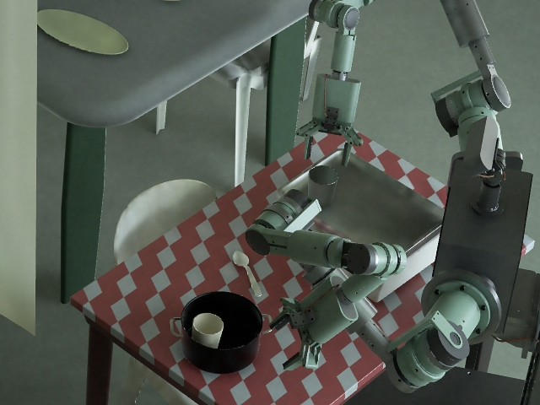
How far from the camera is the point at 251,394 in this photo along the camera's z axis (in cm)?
403.5

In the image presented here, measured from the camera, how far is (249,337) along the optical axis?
416.0cm

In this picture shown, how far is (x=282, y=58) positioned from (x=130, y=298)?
4.737 feet

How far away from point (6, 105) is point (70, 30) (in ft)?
3.30

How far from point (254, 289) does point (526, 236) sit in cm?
68.0

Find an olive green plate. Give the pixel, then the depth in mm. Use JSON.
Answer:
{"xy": [62, 28], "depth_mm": 4942}

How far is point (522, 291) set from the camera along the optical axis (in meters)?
4.12

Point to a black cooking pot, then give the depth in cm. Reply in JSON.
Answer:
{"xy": [218, 361], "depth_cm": 403.6}

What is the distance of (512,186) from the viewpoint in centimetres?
403.6

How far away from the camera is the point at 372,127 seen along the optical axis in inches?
233.38

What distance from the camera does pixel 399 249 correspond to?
3494 millimetres

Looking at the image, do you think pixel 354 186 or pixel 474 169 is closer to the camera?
pixel 474 169

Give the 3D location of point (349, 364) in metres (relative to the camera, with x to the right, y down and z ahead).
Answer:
(0.172, 0.348, 4.125)

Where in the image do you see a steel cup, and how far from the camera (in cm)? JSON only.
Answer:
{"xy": [324, 180], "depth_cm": 436.2}

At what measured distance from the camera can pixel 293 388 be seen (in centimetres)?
405.8

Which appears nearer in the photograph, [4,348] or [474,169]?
[474,169]

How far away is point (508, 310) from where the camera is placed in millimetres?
3970

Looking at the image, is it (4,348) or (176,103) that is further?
(176,103)

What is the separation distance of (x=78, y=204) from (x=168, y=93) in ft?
1.41

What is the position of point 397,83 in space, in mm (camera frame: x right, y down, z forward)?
(407, -378, 6106)
